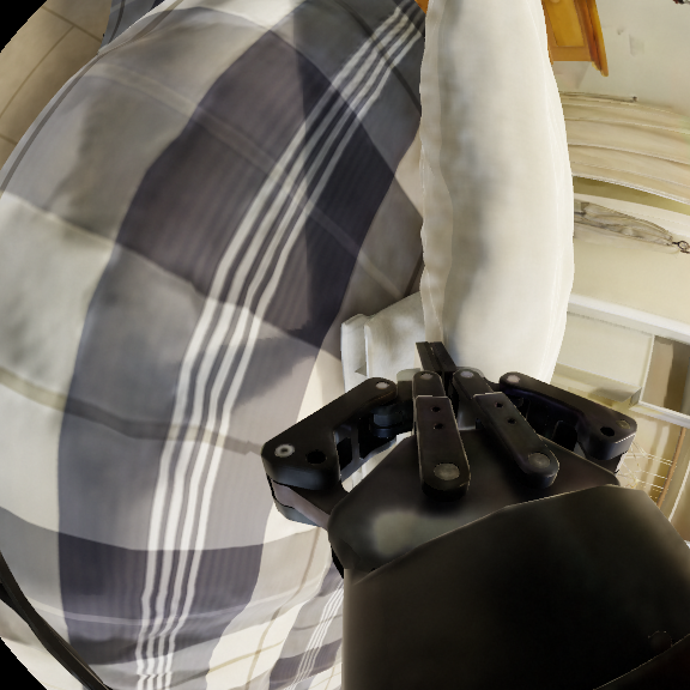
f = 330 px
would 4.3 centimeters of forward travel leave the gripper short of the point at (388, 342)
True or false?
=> true
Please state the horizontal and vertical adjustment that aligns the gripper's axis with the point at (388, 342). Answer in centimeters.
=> 1.6 centimeters to the left, then 2.0 centimeters down
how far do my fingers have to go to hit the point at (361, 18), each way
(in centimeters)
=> 3.7 centimeters to the left, then 24.1 centimeters up, then 8.8 centimeters forward
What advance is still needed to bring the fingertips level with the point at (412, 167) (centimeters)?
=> approx. 13.9 centimeters
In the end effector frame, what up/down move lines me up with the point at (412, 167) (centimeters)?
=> 11.8 centimeters up
